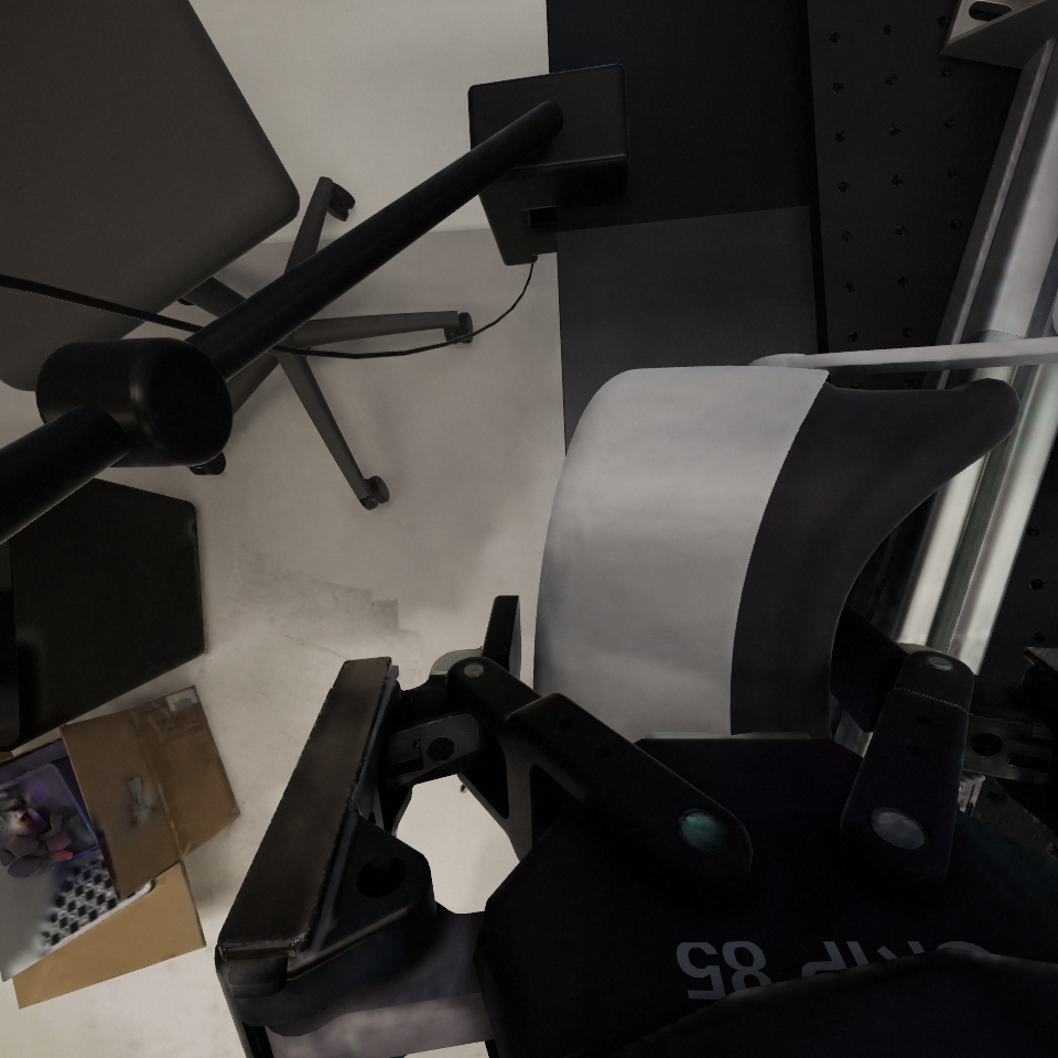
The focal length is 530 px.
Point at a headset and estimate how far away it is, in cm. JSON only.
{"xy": [681, 490], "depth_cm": 12.6}
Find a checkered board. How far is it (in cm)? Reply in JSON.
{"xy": [77, 899], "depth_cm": 88.8}
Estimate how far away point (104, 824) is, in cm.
81.8
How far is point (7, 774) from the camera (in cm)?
93.9
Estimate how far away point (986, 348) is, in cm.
13.0
